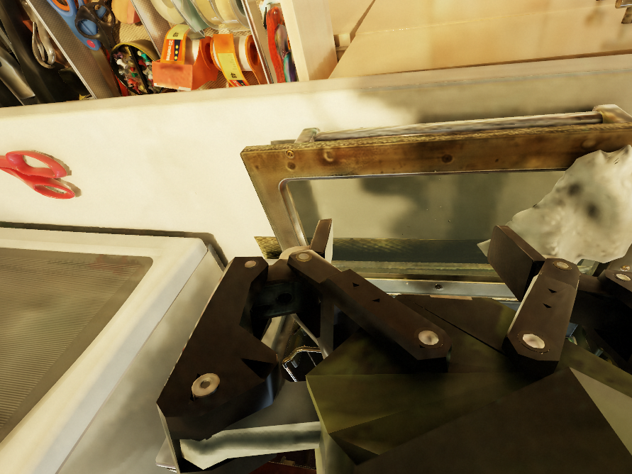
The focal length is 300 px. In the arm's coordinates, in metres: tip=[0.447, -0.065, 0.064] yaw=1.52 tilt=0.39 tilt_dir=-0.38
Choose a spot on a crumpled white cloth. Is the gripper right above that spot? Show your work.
Crumpled white cloth: at (603, 202)
Spot straight below the gripper: (407, 154)
Offset right in the picture: about 0.143 m
Offset up in the picture: about -0.010 m
Picture right, in the arm's axes = (cos(yaw), sin(yaw)) = (cos(1.52), sin(1.52)) = (0.051, 0.999)
Picture up, in the arm's axes = (-sin(yaw), cos(yaw)) = (-0.999, 0.051)
Move = offset right * picture right + offset up * picture up = 0.143 * (0.051, 0.999) + (-0.010) * (-0.999, 0.051) = (0.017, 0.142) m
Target = tip + move = (0.447, -0.065) + (0.017, 0.142) = (0.464, 0.077) m
Distance to move = sqrt(0.017^2 + 0.142^2) = 0.143 m
Lined up (within 0.02 m)? 0.143 >= 0.02, so no
